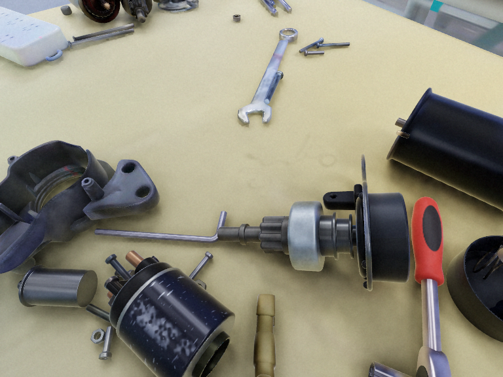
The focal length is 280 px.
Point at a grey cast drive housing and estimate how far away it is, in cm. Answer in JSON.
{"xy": [25, 188], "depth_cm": 23.5}
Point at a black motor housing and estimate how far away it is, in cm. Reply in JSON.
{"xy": [429, 146], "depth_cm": 21.9}
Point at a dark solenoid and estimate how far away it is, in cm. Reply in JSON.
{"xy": [164, 330], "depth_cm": 14.4}
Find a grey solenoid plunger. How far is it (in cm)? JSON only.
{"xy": [44, 287], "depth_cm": 18.4}
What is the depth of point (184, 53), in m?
0.406
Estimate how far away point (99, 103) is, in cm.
34.1
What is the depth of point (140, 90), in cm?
35.5
